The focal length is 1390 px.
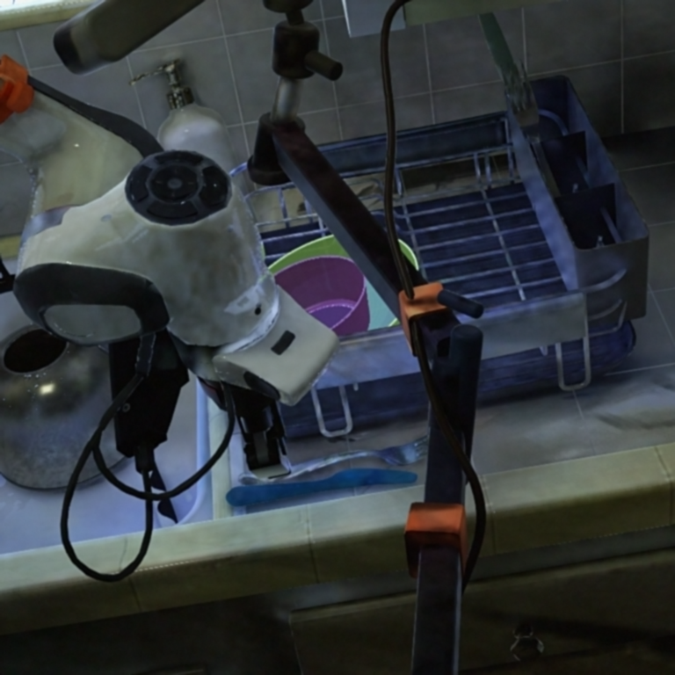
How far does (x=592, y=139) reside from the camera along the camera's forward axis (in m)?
1.363

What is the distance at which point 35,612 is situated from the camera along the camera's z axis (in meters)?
1.210

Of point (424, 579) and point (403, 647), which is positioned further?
point (403, 647)

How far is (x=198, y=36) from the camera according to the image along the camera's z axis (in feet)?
4.912

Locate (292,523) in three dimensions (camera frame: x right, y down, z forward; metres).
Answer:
(-0.040, 0.162, 1.216)

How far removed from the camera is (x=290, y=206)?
1.605 meters

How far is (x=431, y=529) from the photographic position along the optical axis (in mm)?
636

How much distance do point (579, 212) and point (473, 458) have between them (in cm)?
25.3

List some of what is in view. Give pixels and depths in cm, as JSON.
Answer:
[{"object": "blue utensil", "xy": [250, 493], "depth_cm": 124.9}, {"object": "fork", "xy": [526, 119], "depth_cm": 136.3}]

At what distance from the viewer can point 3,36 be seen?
4.840ft

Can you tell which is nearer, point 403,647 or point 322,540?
point 322,540

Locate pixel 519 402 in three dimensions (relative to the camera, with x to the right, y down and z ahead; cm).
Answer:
(17.1, 6.1, 130.8)

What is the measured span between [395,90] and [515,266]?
303 millimetres

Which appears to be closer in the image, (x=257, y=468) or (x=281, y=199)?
(x=257, y=468)

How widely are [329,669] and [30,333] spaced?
56.7 cm

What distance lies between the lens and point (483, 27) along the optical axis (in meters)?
1.446

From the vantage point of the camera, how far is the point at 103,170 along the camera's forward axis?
1.006m

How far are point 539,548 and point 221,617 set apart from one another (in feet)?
0.961
